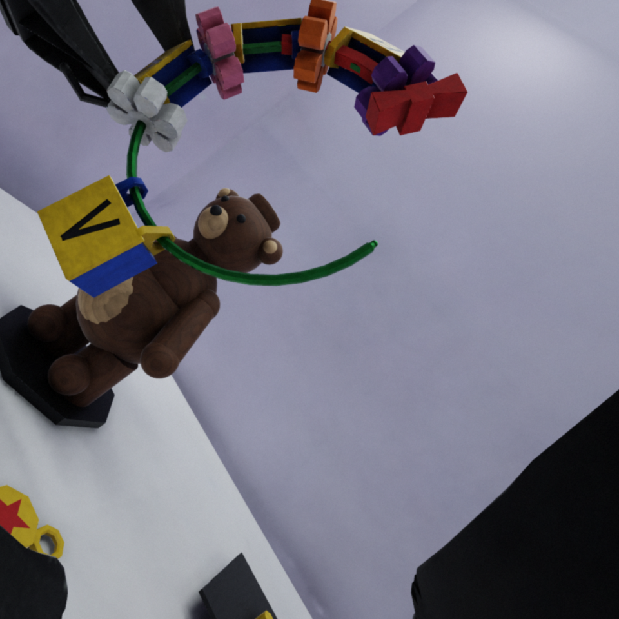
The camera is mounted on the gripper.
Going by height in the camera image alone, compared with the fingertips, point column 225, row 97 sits higher.
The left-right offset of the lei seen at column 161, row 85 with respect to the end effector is 5.1 centimeters left.
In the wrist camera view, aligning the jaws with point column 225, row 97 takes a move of 2.1 centimeters left and 19.8 centimeters up.
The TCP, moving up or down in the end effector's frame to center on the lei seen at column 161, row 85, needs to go 17.9 centimeters up.
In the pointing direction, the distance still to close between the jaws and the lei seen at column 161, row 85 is 11.3 centimeters.
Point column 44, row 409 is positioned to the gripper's left.
